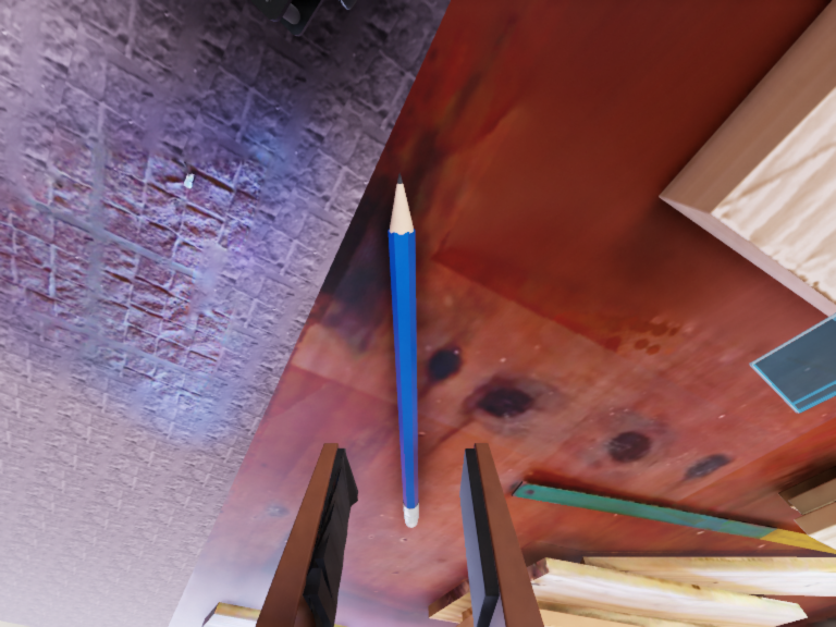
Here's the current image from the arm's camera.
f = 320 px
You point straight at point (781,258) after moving 9.2 centimeters to the right and 6.9 centimeters up.
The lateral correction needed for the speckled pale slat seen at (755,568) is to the right.
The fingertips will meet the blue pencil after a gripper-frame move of 0.1 centimeters to the left, 2.1 centimeters up and 2.4 centimeters forward.
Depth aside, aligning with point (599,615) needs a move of 12.0 centimeters to the right and 17.5 centimeters down.
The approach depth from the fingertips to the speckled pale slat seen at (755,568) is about 2.2 centimeters.
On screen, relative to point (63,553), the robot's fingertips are higher.
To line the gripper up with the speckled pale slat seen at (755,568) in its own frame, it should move 20.4 centimeters to the right and 13.1 centimeters down.
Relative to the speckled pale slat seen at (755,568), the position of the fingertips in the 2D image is higher.
